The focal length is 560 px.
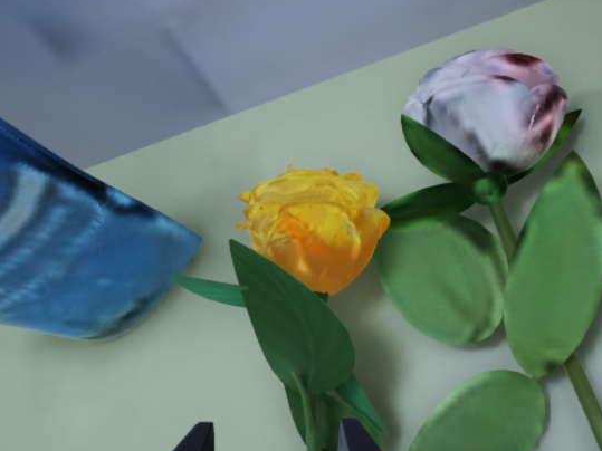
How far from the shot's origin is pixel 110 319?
24.4 cm

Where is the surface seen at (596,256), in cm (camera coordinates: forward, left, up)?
(15.3, -7.9, -0.8)

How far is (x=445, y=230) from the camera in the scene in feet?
0.605

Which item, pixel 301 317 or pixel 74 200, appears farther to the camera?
pixel 74 200

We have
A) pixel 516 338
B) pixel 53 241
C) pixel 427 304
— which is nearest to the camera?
pixel 516 338

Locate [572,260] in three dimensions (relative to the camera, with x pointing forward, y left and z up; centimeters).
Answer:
(15.7, -7.5, -1.0)

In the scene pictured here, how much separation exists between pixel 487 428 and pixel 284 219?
8.5 centimetres

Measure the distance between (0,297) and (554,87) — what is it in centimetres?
21.0

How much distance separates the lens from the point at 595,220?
0.509 feet

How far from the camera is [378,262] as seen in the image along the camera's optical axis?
195mm

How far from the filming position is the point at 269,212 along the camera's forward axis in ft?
0.580

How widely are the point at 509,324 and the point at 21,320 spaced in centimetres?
19.1

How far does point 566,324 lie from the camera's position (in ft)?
0.508

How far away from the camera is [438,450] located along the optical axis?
0.172 m

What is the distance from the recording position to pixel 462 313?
176 mm

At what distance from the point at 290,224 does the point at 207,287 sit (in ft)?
0.115

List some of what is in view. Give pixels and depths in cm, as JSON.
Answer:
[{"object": "yellow rose", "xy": [301, 272], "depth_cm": 17.5}, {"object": "white rose", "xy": [508, 106], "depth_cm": 16.3}]
